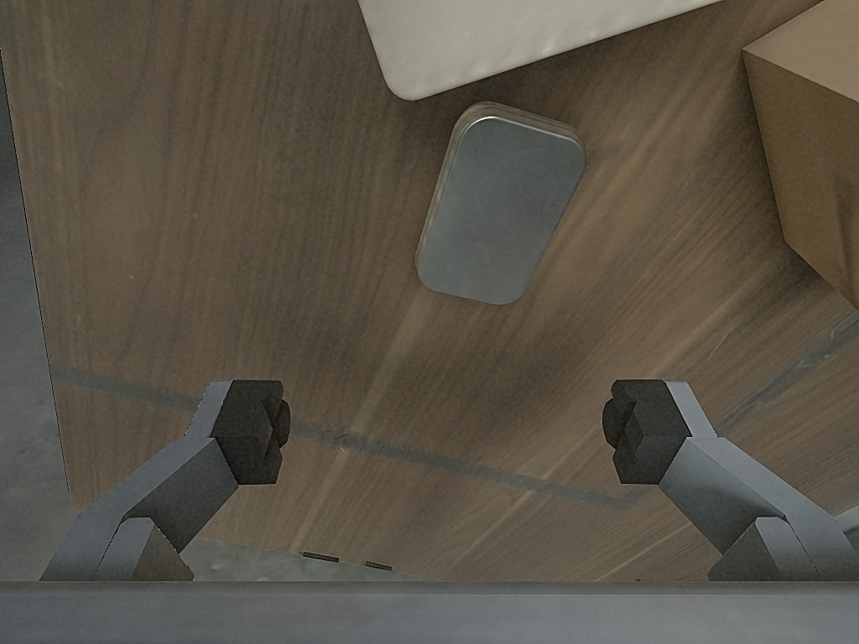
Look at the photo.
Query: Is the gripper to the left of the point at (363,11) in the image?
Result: Nope
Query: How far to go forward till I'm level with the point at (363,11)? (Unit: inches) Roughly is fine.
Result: It's 2 inches.
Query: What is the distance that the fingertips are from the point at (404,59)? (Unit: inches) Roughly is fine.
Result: Looks like 3 inches.
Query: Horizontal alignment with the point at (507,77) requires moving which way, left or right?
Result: Right for the point at (507,77).
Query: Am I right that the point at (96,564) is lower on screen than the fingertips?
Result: Yep.
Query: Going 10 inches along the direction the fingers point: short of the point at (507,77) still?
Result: Nope
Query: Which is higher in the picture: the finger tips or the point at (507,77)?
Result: In the picture, the point at (507,77) appears higher than the finger tips.
